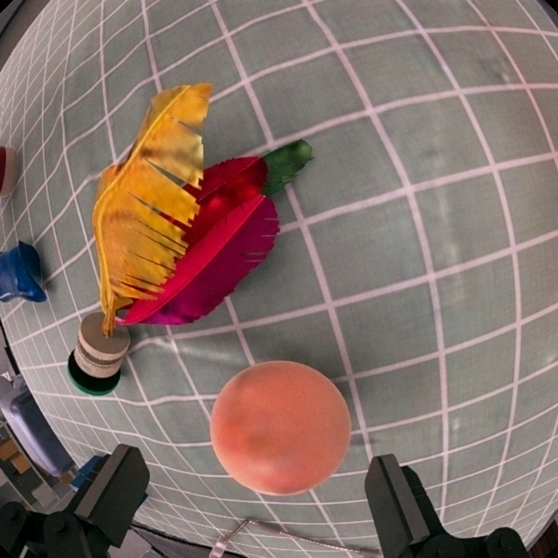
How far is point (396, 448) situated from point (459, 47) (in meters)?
0.223

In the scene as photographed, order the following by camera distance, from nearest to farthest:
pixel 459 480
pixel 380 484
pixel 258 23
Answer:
pixel 380 484 < pixel 258 23 < pixel 459 480

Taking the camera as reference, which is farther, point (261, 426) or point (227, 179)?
point (227, 179)

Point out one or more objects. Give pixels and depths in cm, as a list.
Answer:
- wire stand (369, 552): 15.0 cm
- blue snack packet (18, 282): 14.6 cm
- ball (289, 438): 7.7 cm

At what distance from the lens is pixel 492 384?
0.104 m

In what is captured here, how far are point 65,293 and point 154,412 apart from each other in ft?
0.397

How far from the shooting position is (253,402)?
86 millimetres

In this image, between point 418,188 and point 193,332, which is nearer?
point 418,188

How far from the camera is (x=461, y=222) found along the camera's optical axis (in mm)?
96

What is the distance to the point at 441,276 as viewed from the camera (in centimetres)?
10.3

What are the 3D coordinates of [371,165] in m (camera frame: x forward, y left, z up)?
(0.100, -0.039, 0.048)

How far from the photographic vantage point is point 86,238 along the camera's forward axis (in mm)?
146

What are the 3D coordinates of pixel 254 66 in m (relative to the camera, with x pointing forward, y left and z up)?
(0.101, 0.012, 0.104)

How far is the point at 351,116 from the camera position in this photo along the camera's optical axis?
9.8 centimetres

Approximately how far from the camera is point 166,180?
6.7 cm

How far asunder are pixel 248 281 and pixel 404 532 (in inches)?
4.60

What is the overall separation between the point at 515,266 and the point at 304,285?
0.105 metres

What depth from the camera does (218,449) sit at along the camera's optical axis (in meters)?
0.085
